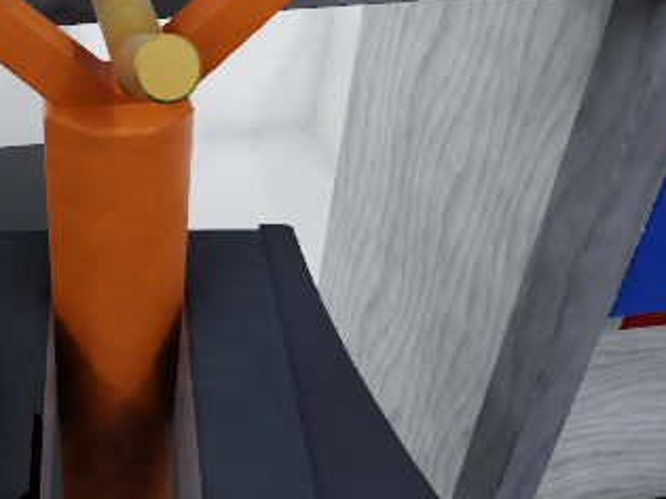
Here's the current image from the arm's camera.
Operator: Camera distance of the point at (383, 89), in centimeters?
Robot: It's 21.6 cm away.
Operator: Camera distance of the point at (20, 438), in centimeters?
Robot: It's 8.7 cm away.
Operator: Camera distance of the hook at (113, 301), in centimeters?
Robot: It's 9.8 cm away.
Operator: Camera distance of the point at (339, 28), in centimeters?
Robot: It's 51.5 cm away.
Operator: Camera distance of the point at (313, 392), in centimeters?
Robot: It's 9.8 cm away.
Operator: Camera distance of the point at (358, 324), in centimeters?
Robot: It's 24.5 cm away.
